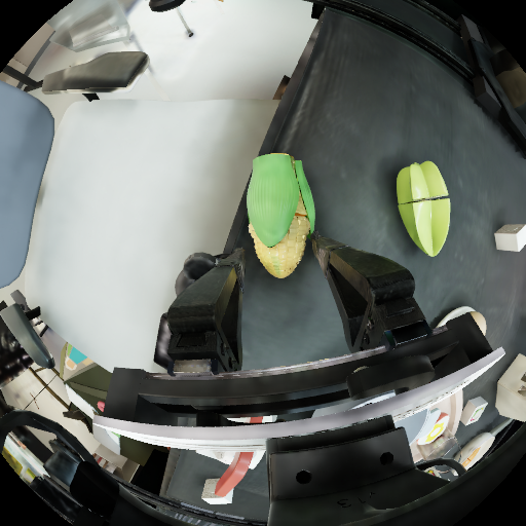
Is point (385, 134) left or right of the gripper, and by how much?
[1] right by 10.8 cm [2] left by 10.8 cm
1
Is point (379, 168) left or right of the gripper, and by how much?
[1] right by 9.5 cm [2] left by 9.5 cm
1
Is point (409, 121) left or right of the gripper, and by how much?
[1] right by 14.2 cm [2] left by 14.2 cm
1
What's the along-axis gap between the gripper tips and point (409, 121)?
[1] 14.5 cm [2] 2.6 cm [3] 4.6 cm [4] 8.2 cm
4
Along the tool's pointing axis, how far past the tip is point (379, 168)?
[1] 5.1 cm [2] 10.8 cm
1
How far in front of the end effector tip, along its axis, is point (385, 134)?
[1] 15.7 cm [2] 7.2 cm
2
